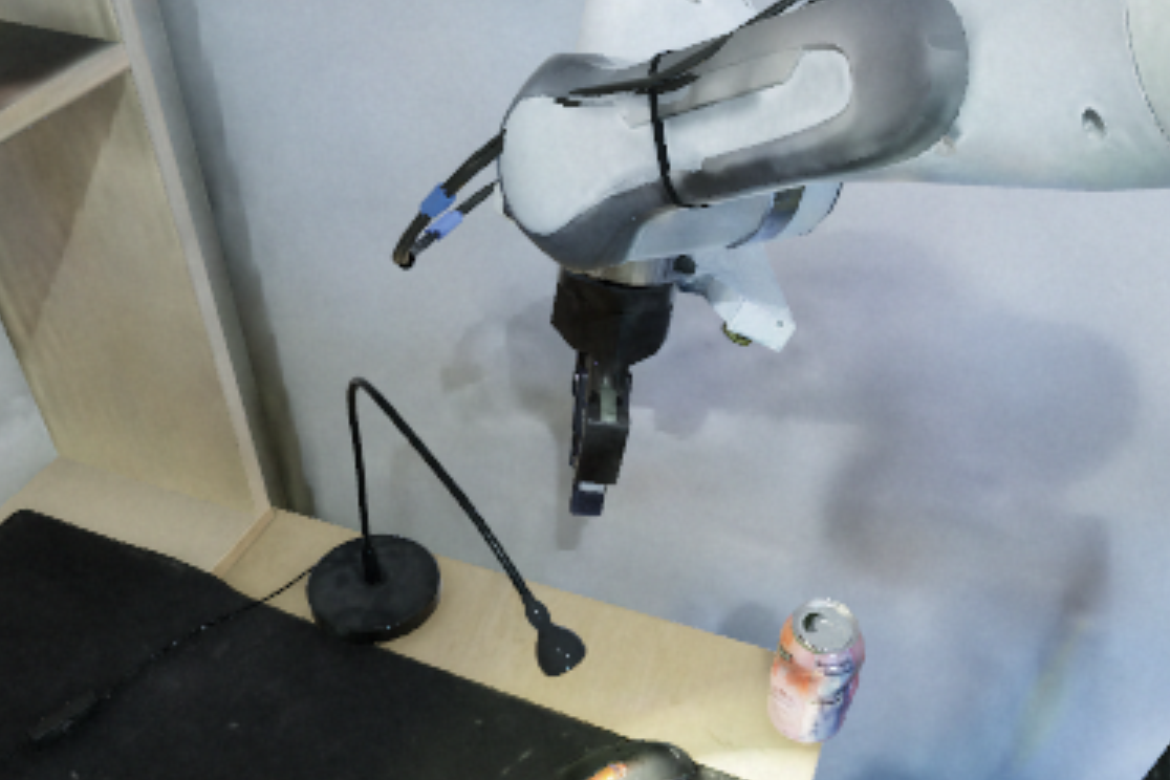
the pink drink can actual length: 12.4 cm
the black cable switch at (67, 718) depth: 92.5 cm
